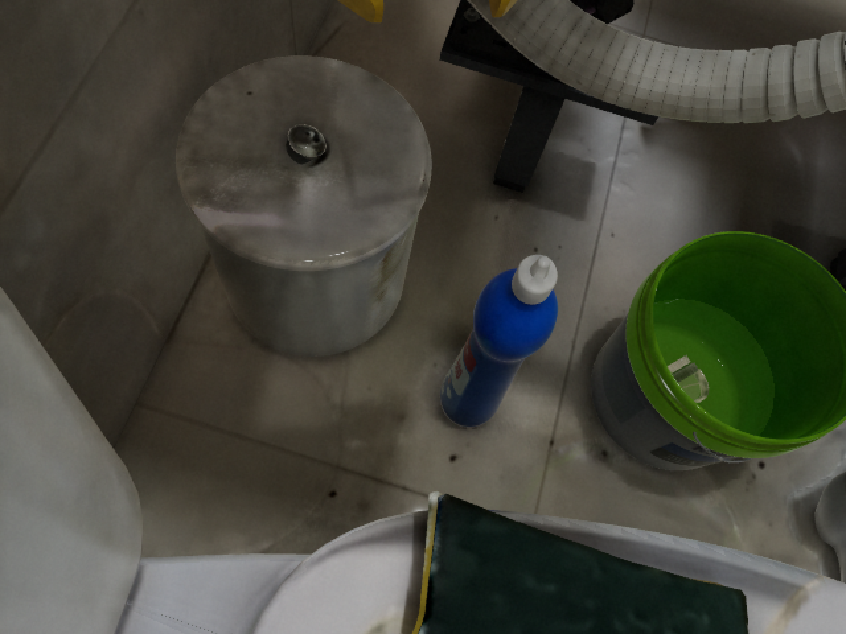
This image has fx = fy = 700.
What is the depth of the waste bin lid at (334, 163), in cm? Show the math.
True span ≈ 20.4 cm
Opposite edges: (176, 163), (432, 163)
Span in the image = 432 - 176 = 256 px
Distance = focal length · true span / span in the image = 700 · 20.4 / 256 = 55.8 cm
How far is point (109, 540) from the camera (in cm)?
21.4
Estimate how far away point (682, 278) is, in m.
0.69
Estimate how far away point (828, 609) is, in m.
0.27
